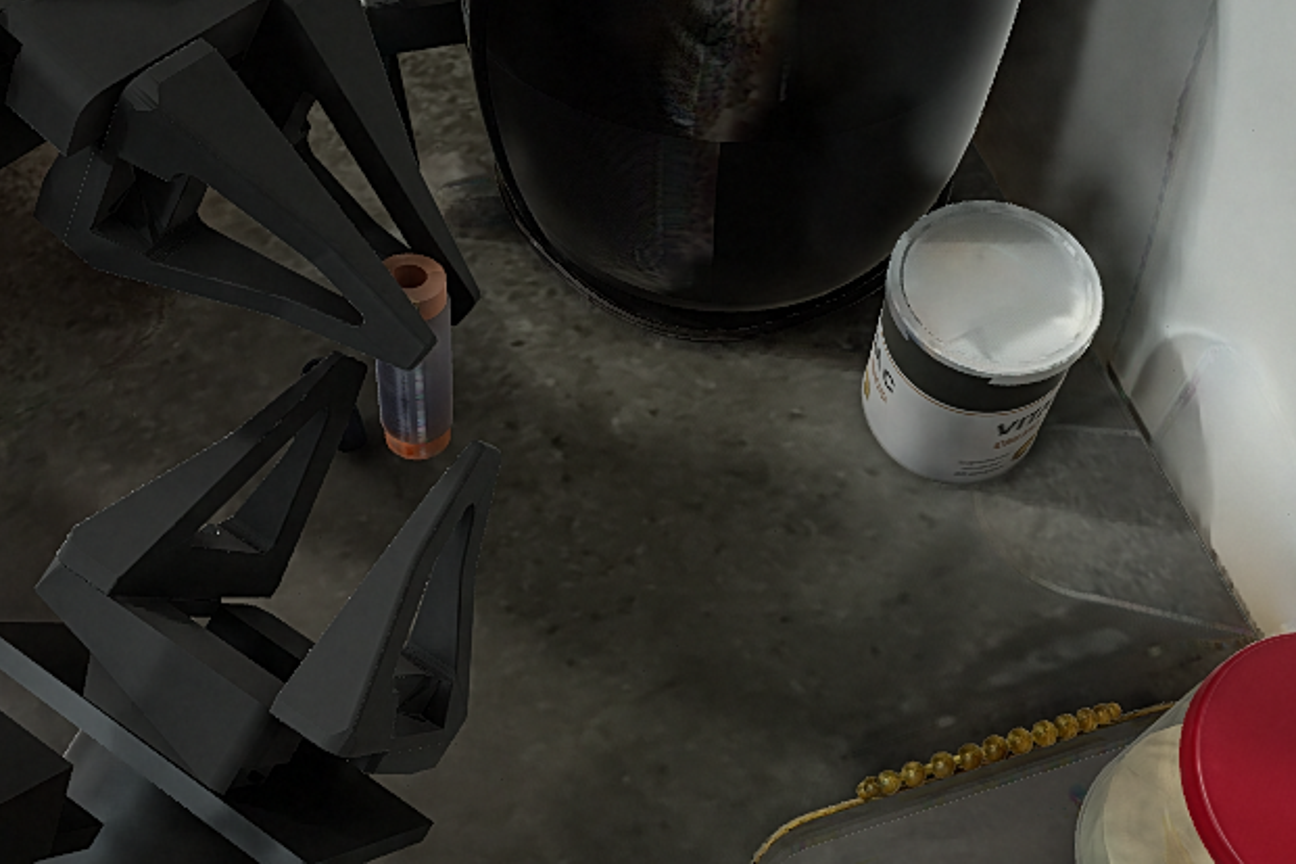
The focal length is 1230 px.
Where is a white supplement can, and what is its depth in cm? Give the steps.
Pixel: (971, 422)
Opposite edges: (866, 370), (1034, 437)
Apparent size = √((1034 − 866)² + (437 − 370)²) = 181 px
True size ≈ 8.7 cm
Distance = focal length × true size / apparent size = 1230 × 8.7 / 181 = 59.1 cm
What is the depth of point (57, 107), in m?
0.23
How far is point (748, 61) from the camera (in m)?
0.48
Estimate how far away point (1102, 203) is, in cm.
62.7
